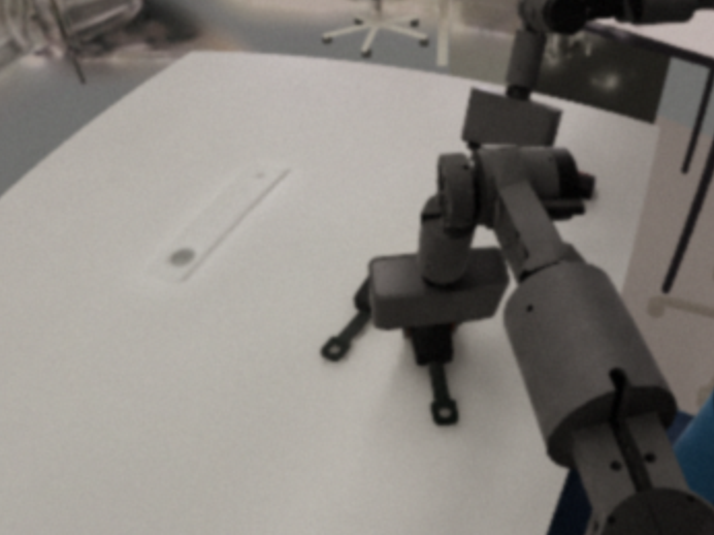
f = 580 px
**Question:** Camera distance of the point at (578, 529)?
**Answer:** 94.3 centimeters.

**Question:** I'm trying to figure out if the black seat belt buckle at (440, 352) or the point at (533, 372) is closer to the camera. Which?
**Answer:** The point at (533, 372).

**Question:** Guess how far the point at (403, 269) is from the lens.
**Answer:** 57.2 centimeters.

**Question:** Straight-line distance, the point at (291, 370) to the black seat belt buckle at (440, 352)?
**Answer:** 18.0 centimeters.

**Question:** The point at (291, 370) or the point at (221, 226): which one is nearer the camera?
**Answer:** The point at (291, 370).

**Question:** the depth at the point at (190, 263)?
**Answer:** 85.9 centimeters.

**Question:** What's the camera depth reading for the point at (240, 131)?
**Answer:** 114.1 centimeters.

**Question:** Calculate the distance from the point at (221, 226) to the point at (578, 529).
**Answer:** 83.0 centimeters.

